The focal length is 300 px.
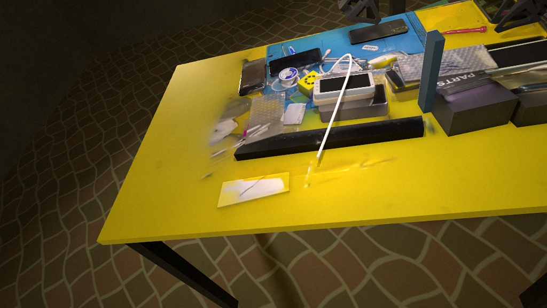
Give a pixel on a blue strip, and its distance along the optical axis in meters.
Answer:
[428, 83], 0.584 meters

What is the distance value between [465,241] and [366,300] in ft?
1.476

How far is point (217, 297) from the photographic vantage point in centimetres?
106.2

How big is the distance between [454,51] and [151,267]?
1494mm

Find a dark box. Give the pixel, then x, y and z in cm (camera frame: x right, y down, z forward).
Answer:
[463, 110], at (35.1, -8.0, 54.6)

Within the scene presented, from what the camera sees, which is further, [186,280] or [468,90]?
[186,280]

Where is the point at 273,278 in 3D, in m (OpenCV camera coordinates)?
(0.001, 0.527, 1.253)

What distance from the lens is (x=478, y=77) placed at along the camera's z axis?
1.947ft

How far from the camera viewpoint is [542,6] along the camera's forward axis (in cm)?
63.6

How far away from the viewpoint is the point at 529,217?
1.141 metres

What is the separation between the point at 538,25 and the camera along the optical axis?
71.9cm

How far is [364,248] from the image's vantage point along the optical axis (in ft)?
4.046

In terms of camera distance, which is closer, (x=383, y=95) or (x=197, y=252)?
(x=383, y=95)

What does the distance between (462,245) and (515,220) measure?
22.9cm

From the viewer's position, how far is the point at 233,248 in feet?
4.572

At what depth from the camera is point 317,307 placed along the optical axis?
3.729ft

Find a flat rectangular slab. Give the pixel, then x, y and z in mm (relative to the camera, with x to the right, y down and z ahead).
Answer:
(245, 193), at (-60, 85, 634)

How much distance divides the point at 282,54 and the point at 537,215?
1150mm

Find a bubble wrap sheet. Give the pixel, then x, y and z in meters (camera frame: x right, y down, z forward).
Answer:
[260,117], at (-0.033, -0.096, 0.771)

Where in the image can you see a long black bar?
[393, 131]

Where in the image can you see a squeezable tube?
(374, 63)

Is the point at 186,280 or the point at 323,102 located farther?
the point at 186,280

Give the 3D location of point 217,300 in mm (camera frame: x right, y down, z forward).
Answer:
(-208, 542, 1091)
